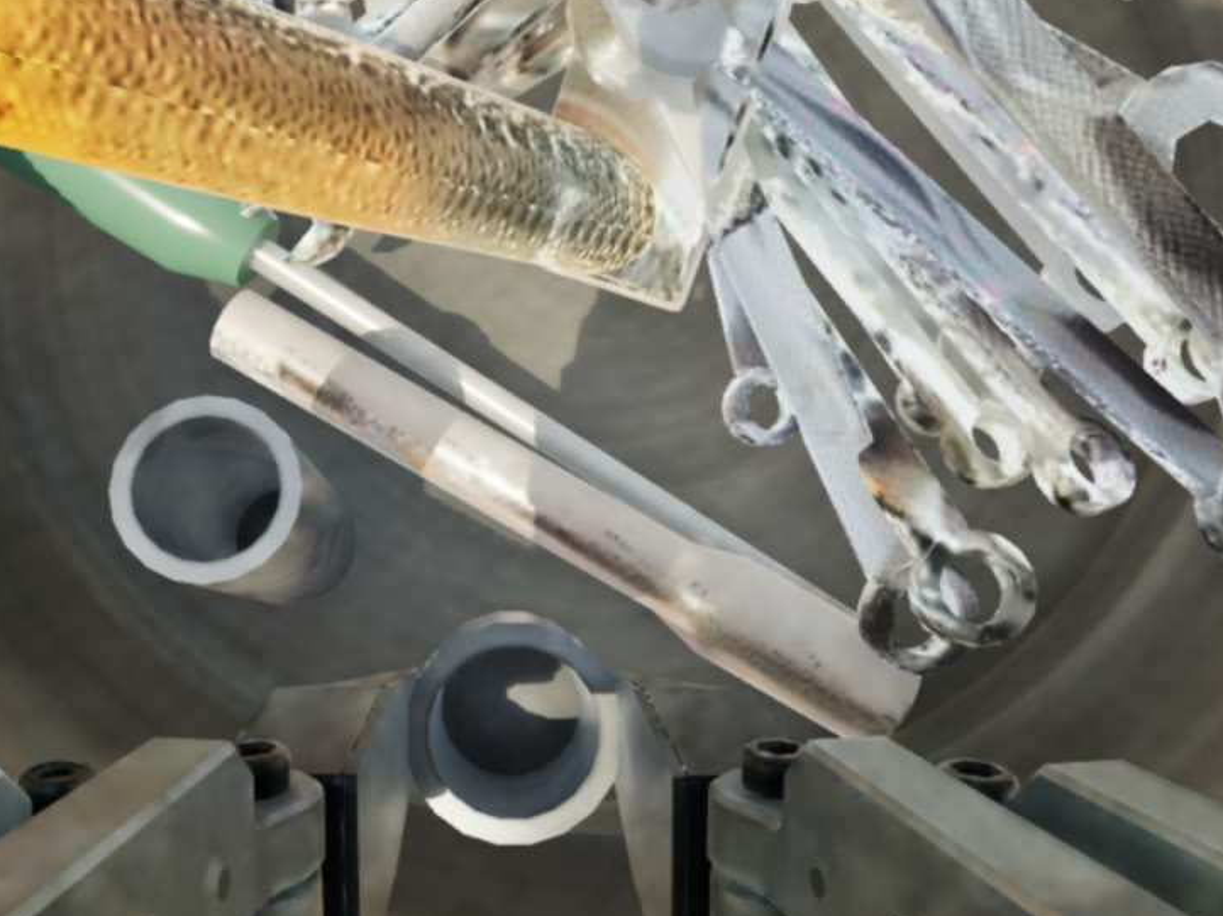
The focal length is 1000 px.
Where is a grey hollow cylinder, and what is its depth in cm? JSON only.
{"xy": [180, 512], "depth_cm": 16.3}
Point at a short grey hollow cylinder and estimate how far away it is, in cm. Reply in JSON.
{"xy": [485, 735], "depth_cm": 14.3}
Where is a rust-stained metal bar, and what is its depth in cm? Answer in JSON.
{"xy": [730, 629], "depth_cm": 19.8}
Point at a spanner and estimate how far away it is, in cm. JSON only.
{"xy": [729, 214], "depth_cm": 18.4}
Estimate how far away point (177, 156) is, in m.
0.129
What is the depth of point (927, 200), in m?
0.182
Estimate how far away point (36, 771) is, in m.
0.069
